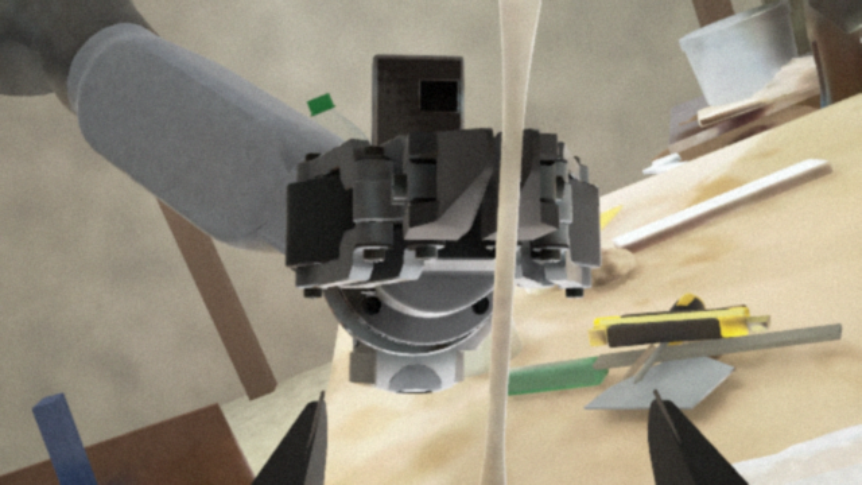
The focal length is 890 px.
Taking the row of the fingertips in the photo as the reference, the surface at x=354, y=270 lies above it.
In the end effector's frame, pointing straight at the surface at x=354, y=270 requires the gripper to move down.
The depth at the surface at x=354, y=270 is 22.4cm.
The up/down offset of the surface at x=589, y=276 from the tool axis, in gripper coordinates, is 7.2cm down.
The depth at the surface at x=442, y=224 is 18.0cm.
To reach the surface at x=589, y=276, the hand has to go right.
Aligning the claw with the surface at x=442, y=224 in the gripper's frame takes 0.4cm left and 1.9cm down.
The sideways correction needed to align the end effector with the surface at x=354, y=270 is 2.5cm left.
